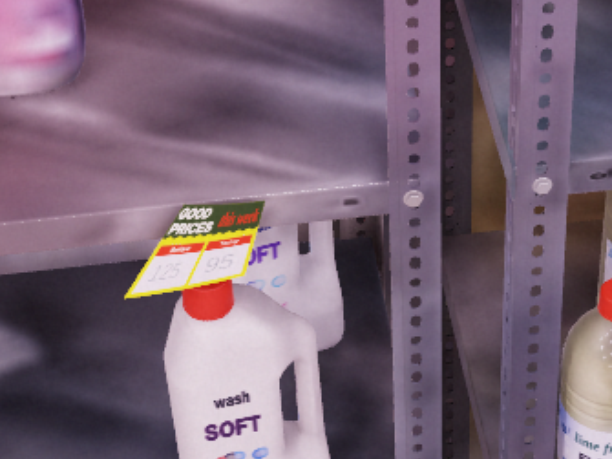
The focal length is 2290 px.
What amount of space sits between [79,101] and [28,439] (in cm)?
39.5

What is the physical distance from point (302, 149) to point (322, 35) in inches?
5.25

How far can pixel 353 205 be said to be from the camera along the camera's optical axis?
1581 millimetres

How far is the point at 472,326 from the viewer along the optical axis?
2015 millimetres

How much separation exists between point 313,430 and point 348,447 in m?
0.117

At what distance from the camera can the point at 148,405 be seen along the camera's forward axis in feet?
6.422

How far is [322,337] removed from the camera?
1.979 metres

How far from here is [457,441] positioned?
2.300 metres

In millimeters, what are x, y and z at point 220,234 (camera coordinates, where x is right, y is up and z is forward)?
(-59, -4, 1572)

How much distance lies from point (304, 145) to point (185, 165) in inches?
3.33

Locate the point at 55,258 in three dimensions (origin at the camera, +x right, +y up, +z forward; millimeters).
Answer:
(-233, -27, 2134)

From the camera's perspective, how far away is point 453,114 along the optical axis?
6.647 feet

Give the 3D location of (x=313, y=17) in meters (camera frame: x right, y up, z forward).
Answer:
(0.006, 0.159, 1.719)

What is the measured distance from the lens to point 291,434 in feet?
5.948

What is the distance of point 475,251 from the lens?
209.0 cm

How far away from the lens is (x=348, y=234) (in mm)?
2107

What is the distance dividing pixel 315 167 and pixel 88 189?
0.157m
